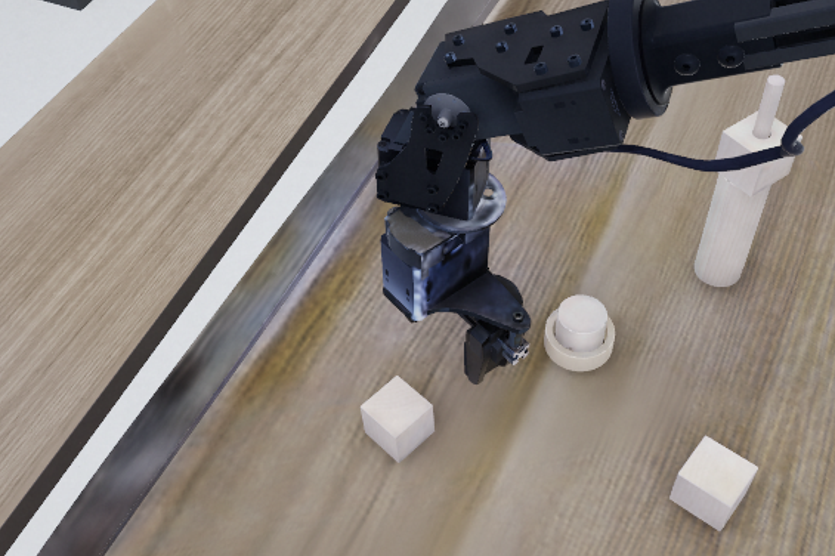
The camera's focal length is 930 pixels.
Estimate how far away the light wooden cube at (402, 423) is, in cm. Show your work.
Physical size ≈ 4.0 cm
Endpoints: (374, 395), (421, 442)
Apparent size = √((421 − 374)² + (442 − 395)²) = 66 px
Distance from the camera = focal length × physical size / apparent size = 930 × 4.0 / 66 = 56.4 cm
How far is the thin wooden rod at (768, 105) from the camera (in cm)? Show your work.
Physical size ≈ 3.7 cm
Endpoints: (759, 138), (777, 75)
Apparent size = √((777 − 759)² + (138 − 75)²) = 66 px
Distance from the camera = focal length × physical size / apparent size = 930 × 3.7 / 66 = 52.1 cm
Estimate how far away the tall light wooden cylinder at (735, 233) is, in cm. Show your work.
Physical size ≈ 2.9 cm
Endpoints: (704, 225), (753, 238)
Apparent size = √((753 − 704)² + (238 − 225)²) = 51 px
Distance from the camera = focal length × physical size / apparent size = 930 × 2.9 / 51 = 52.9 cm
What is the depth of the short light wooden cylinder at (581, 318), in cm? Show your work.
Physical size ≈ 3.4 cm
Endpoints: (577, 351), (584, 295)
Apparent size = √((584 − 577)² + (351 − 295)²) = 56 px
Distance from the camera = focal length × physical size / apparent size = 930 × 3.4 / 56 = 56.5 cm
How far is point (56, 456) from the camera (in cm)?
40.0
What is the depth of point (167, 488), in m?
0.53
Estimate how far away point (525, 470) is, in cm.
52.5
